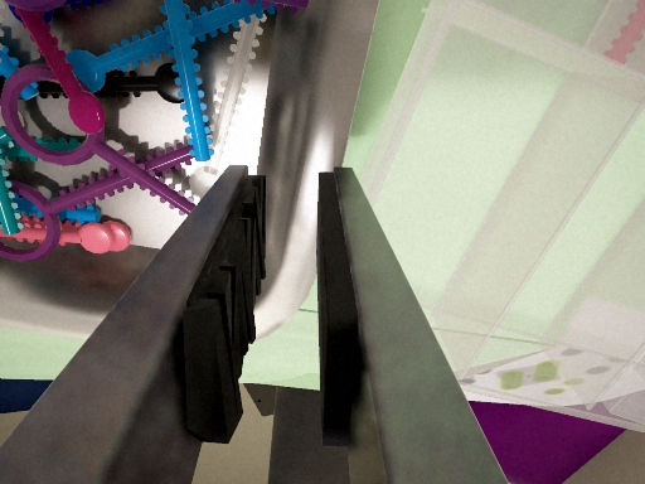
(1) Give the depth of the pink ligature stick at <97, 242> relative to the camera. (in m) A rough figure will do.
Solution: approximately 0.13 meters
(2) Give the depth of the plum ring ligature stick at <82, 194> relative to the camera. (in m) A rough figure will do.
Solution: approximately 0.12 meters
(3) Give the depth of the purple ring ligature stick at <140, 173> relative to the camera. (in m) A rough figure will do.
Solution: approximately 0.12 meters
